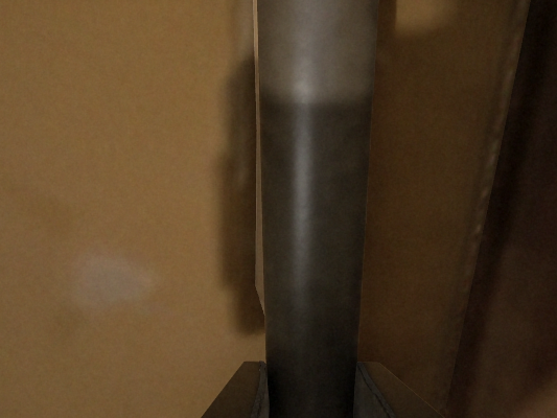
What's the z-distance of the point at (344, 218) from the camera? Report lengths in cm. 8.0 cm, roughly.
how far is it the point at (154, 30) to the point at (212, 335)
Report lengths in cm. Approximately 7.4 cm.
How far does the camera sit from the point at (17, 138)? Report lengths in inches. 3.6 in.
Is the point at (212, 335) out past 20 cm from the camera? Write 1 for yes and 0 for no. 0
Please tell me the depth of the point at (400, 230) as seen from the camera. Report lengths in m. The camera is 0.125 m from the point at (400, 230).
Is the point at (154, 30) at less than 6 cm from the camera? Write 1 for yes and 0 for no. 0
